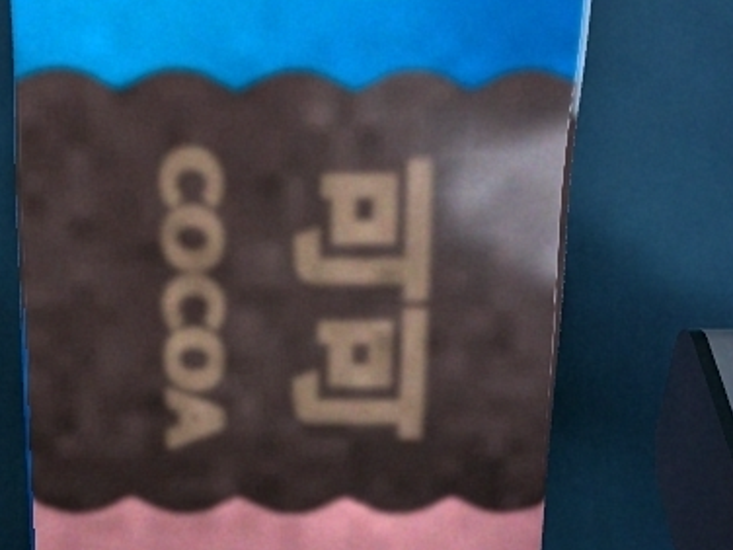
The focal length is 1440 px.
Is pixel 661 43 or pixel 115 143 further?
pixel 661 43

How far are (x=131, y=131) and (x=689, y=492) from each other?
0.224 ft

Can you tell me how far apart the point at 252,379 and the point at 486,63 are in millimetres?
37

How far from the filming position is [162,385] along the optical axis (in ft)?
0.451

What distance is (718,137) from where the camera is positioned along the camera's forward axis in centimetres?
18.3

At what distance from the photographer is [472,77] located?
13.0cm

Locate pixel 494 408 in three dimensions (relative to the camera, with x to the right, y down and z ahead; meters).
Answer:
(0.012, 0.013, 0.140)

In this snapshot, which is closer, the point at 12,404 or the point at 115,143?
the point at 115,143

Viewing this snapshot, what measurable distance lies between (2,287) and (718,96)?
3.70 inches

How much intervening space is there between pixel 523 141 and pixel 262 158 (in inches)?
0.94

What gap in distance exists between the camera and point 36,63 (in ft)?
0.416

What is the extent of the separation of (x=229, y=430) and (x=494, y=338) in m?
0.027

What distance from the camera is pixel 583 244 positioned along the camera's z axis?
0.186 m

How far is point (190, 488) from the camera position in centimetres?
14.1

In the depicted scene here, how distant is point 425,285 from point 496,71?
0.021 meters

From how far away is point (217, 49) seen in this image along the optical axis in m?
0.127

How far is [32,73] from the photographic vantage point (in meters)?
0.127

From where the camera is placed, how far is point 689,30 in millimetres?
178

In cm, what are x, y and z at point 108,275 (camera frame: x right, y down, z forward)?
(-2.4, 0.0, 13.4)

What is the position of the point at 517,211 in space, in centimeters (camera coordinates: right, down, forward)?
(1.4, -0.6, 13.4)
